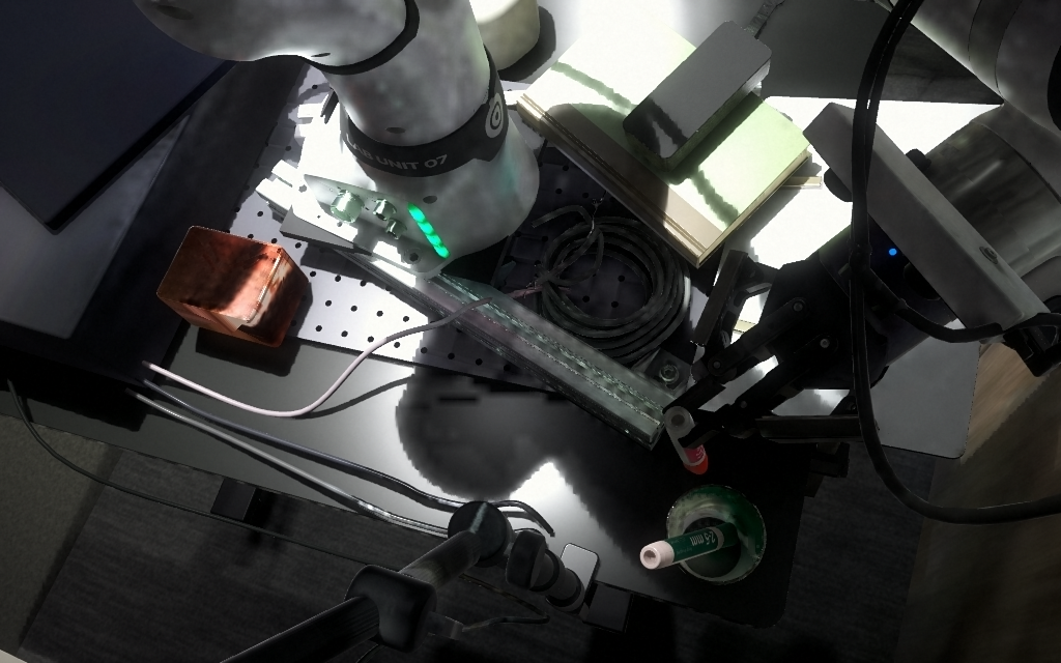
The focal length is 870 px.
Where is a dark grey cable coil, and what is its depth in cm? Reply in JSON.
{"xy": [591, 228], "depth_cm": 75.6}
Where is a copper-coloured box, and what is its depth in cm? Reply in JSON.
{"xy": [256, 294], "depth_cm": 72.1}
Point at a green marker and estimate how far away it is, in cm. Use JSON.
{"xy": [651, 560], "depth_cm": 57.2}
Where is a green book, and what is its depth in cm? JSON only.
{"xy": [614, 57], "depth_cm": 75.2}
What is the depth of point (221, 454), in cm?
75.3
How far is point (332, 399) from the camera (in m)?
0.759
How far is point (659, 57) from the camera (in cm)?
74.4
